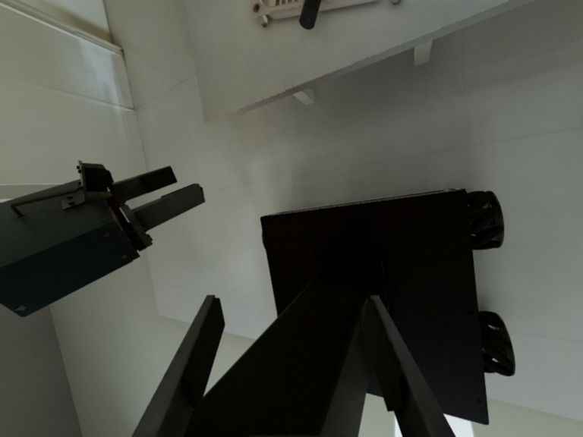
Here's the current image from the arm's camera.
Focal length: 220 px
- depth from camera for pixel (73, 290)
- Depth: 17.9 cm.
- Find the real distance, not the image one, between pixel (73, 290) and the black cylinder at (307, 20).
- They're about 48.1 cm apart.
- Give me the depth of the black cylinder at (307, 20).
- The black cylinder at (307, 20) sits about 36.6 cm away.
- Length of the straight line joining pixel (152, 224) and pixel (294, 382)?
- My estimate is 23.0 cm.
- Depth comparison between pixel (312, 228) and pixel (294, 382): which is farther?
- Pixel (312, 228) is the more distant one.
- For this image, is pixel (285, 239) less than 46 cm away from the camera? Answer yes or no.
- No.
